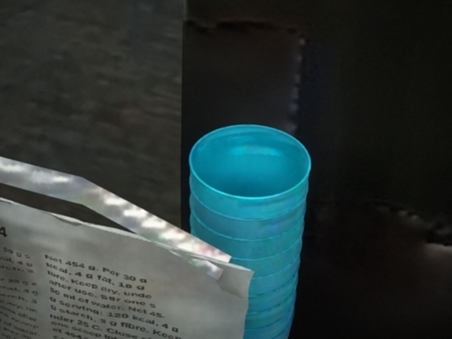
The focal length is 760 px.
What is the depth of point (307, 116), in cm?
84.2
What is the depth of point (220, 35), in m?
0.818
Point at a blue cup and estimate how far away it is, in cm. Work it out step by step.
Position in the image: (245, 169)
Opposite edges: (190, 171), (309, 171)
Apparent span = 309 - 190 = 119 px
Physical span: about 7.8 cm
Distance = focal length * physical span / apparent span = 760 * 7.8 / 119 = 49.8 cm
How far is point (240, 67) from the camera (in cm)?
83.4
